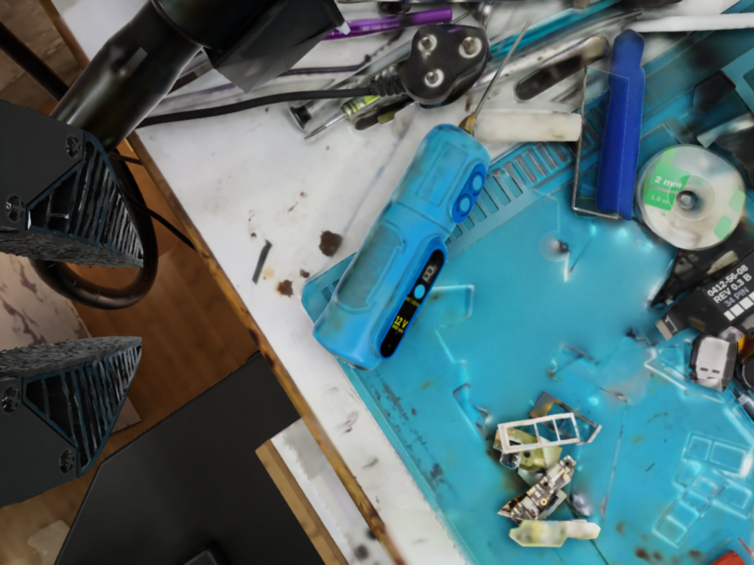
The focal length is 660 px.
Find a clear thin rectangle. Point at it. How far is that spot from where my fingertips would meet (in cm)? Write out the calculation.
Where the fingertips would meet: at (127, 302), depth ≈ 19.6 cm
Clear thin rectangle: at (596, 121), depth ≈ 32.9 cm
Ahead = object depth - fingertip depth = 32.9 - 19.6 = 13.3 cm
Right of the fingertips ≈ 18.3 cm
Down from the fingertips ≈ -8.6 cm
Total distance = √(ahead² + right² + down²) = √(13.3² + 18.3² + (-8.6)²) = 24.2 cm
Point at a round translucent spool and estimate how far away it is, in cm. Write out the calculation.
Pixel: (691, 215)
Edges: (652, 157), (729, 235)
Apparent size = √((729 - 652)² + (235 - 157)²) = 110 px
Actual size ≈ 5.2 cm
Distance from the camera = focal length × actual size / apparent size = 660 × 5.2 / 110 = 31.2 cm
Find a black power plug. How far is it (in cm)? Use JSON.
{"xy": [453, 55], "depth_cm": 32.5}
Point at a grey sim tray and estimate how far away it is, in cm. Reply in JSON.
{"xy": [547, 404], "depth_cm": 33.5}
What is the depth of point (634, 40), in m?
0.33
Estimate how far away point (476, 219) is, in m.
0.34
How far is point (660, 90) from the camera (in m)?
0.34
